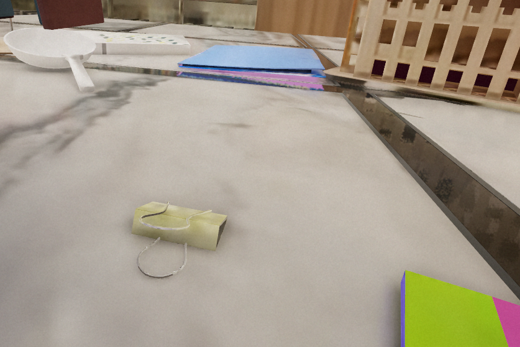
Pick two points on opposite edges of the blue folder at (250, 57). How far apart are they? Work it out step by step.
Real size ≈ 23.1 cm
Opposite edges: (195, 54), (321, 63)
Apparent size = sqrt((321 - 195)^2 + (63 - 54)^2) = 126 px
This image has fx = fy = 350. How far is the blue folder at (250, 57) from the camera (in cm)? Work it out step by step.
Distance from the camera = focal length * real size / apparent size = 350 * 23.1 / 126 = 64.2 cm
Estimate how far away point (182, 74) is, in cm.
51.2
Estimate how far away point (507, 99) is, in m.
0.464
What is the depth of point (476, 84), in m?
0.548
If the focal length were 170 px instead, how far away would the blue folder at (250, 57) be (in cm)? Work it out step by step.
Distance from the camera = focal length * real size / apparent size = 170 * 23.1 / 126 = 31.2 cm
